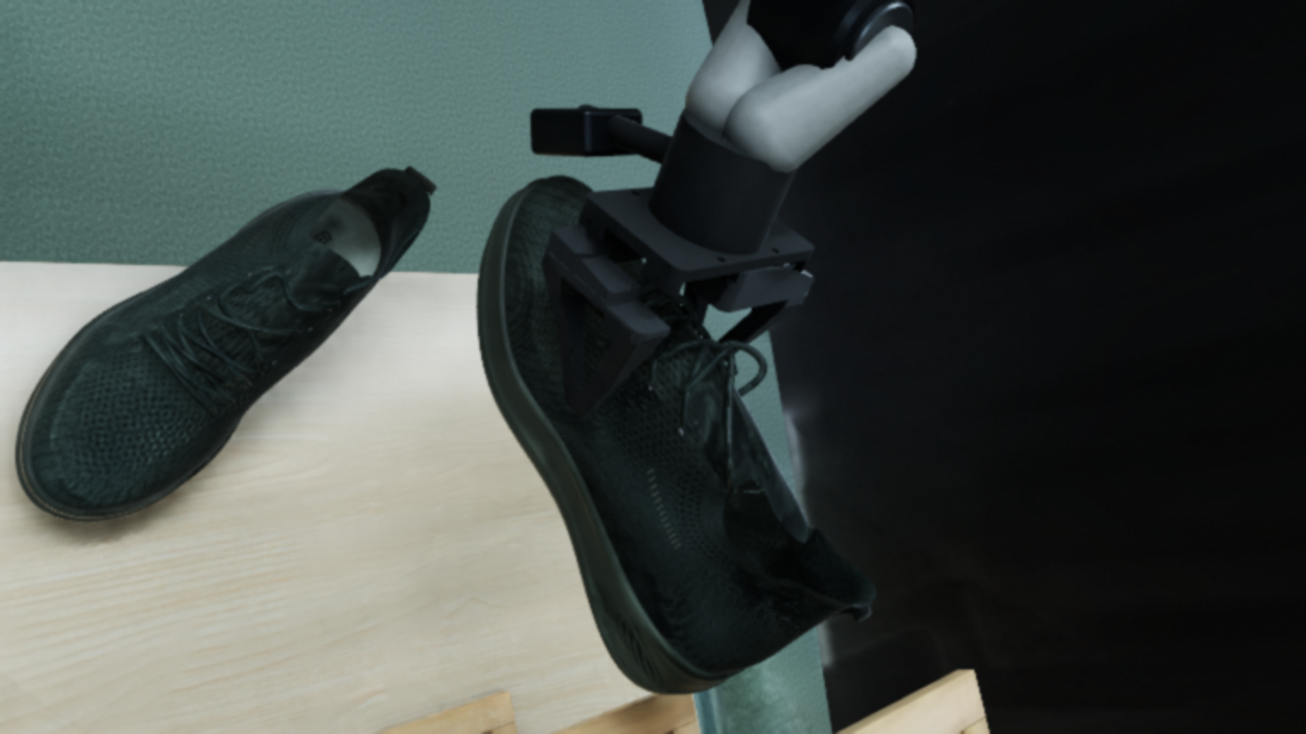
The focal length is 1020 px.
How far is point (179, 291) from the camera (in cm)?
58.2
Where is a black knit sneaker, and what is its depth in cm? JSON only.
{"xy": [72, 461], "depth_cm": 52.6}
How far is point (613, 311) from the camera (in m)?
0.431
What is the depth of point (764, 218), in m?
0.446
